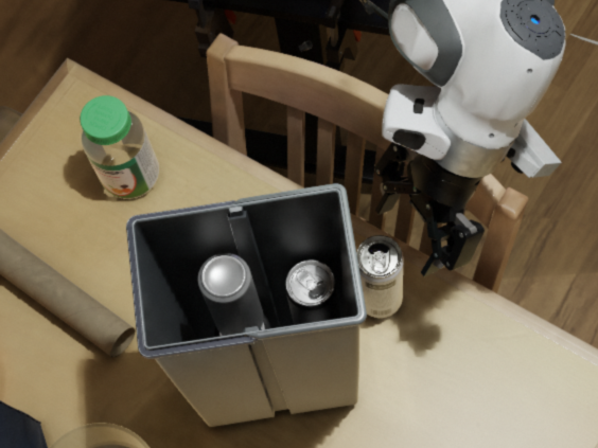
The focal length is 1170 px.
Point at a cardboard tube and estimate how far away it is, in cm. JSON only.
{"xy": [46, 284], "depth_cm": 147.9}
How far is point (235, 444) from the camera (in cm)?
144.7
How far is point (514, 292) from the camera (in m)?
2.323
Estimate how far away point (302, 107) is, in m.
1.562
